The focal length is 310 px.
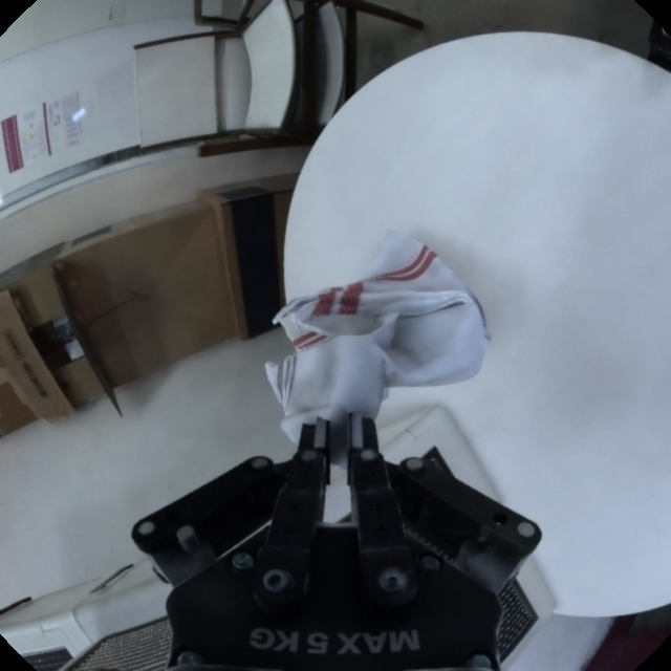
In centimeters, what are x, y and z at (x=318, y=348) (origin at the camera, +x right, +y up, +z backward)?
(-0.9, -0.7, -15.7)

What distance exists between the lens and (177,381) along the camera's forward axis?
105.1cm

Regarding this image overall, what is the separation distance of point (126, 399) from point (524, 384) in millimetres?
1208

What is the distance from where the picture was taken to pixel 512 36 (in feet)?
0.45

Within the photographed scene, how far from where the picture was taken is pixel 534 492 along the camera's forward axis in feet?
0.99

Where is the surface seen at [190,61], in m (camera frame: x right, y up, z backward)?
(-0.524, 0.989, -0.715)

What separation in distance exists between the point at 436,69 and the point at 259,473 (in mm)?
346

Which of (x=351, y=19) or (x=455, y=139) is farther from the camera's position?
(x=351, y=19)

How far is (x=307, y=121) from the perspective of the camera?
75.8 centimetres

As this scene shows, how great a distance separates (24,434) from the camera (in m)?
0.75

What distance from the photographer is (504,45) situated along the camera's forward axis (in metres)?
0.15

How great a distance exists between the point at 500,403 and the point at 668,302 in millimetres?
215

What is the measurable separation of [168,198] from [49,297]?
614 millimetres

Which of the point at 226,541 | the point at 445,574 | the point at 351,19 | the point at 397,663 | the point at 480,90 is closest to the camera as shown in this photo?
the point at 397,663

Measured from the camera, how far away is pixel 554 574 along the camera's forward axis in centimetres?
29.0

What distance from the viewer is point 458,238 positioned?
285 millimetres

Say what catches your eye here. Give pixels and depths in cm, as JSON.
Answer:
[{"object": "kitchen towel", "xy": [441, 324], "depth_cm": 16.0}, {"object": "open carton", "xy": [20, 347], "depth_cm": 62.0}, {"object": "chair", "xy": [174, 111], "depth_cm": 81.8}]

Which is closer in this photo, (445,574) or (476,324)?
(445,574)
